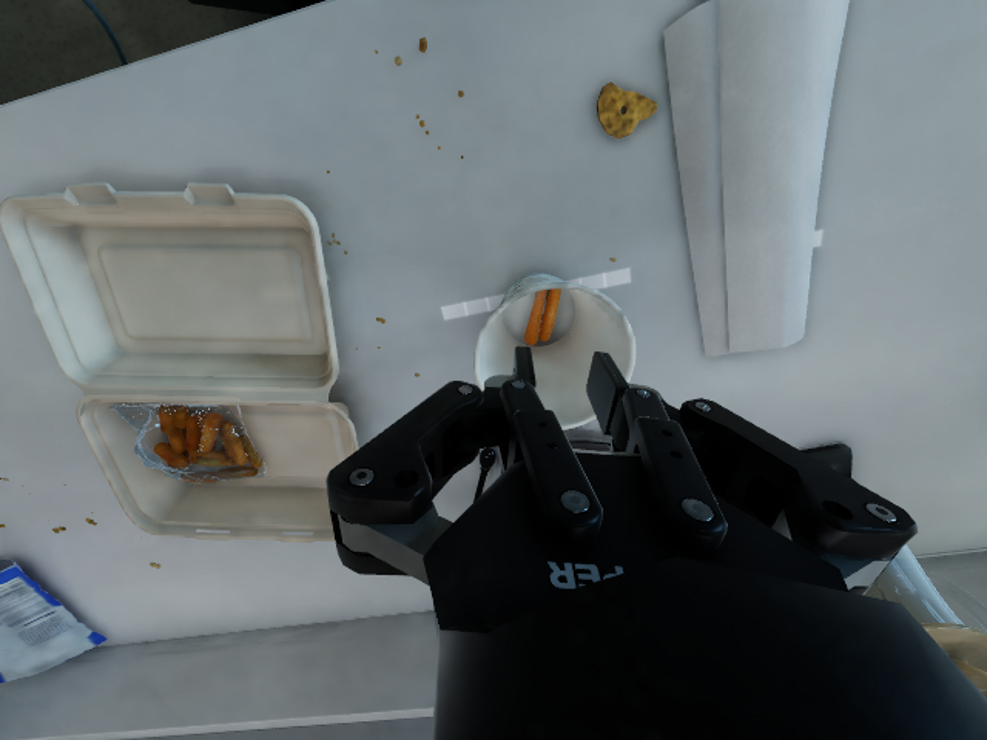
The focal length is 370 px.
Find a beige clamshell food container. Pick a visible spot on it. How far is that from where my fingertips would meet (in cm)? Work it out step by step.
Where the fingertips would meet: at (559, 368), depth ≈ 17.4 cm
Beige clamshell food container: at (136, 289), depth ≈ 30.3 cm
Forward = object depth - fingertip depth = 30.3 - 17.4 = 12.9 cm
Right of the fingertips ≈ -32.4 cm
Down from the fingertips ≈ -6.6 cm
Total distance = sqrt(forward^2 + right^2 + down^2) = sqrt(12.9^2 + (-32.4)^2 + (-6.6)^2) = 35.5 cm
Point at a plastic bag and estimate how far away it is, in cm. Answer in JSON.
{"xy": [210, 457], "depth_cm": 33.5}
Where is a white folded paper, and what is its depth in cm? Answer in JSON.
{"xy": [779, 93], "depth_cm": 22.7}
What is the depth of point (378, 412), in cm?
35.6
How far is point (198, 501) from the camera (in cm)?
38.6
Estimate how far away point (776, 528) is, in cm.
9.7
